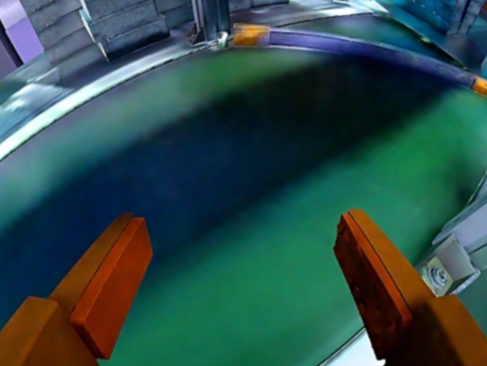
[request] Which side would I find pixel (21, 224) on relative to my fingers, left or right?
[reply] left
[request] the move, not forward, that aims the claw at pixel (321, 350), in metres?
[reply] right 0.063 metres, down 0.126 metres
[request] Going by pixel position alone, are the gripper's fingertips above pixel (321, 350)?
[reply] yes
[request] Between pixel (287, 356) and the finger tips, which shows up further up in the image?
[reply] the finger tips
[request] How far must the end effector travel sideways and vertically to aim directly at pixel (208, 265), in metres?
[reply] left 0.022 metres, down 0.091 metres
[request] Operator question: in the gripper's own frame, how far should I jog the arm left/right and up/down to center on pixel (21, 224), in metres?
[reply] left 0.229 metres, down 0.080 metres
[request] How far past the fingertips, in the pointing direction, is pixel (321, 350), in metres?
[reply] 0.044 metres
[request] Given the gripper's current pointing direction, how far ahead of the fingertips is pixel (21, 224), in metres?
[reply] 0.124 metres
